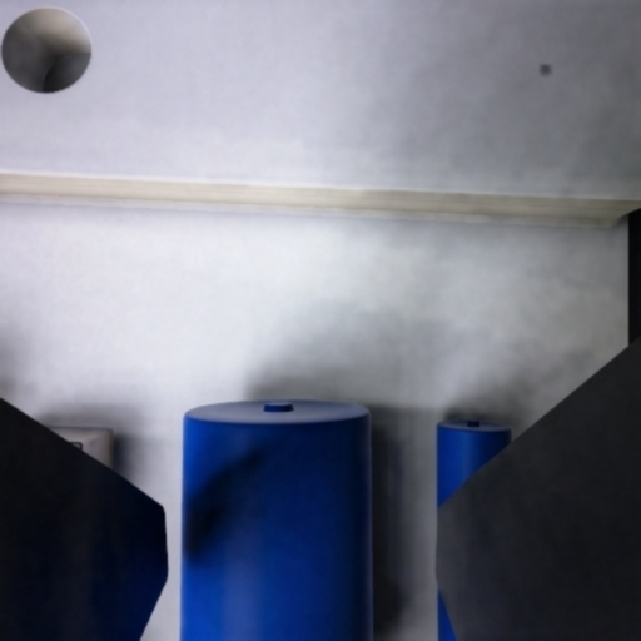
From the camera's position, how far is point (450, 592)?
0.063 m

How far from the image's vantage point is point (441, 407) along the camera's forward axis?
0.100 meters

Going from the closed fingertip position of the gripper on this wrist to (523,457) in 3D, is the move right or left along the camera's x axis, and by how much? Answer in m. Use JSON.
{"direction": "right", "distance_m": 0.021}

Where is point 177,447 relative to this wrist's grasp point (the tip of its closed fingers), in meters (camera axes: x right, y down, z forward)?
(-0.027, -0.006, 0.029)

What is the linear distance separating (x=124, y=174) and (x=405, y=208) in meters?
0.056

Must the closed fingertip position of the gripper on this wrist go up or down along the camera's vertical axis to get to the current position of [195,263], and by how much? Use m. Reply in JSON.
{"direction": "up", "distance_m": 0.045}

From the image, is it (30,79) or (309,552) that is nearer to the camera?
(309,552)

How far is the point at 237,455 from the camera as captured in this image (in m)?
0.068

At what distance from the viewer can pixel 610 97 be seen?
0.091m

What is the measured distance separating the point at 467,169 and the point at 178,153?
0.180ft

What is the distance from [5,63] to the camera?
9.0 centimetres

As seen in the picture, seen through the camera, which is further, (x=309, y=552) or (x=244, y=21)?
(x=244, y=21)

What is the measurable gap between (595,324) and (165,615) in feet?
0.358

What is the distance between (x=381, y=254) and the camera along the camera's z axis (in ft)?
0.335

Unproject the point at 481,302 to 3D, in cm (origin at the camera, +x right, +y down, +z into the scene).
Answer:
(3.5, -0.4, 10.2)

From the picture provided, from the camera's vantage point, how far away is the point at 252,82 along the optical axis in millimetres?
90

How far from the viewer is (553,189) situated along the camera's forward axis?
0.294 ft

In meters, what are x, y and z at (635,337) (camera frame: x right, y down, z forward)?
(0.072, 0.004, 0.108)

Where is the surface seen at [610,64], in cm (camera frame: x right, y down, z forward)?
(5.6, -5.0, 9.1)

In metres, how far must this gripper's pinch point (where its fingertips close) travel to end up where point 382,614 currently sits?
0.043

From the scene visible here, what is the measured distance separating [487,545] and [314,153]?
71mm

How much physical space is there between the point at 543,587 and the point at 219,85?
0.092 m

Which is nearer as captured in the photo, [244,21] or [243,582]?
[243,582]

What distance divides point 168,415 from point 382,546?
0.053 meters

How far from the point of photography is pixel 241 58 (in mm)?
90
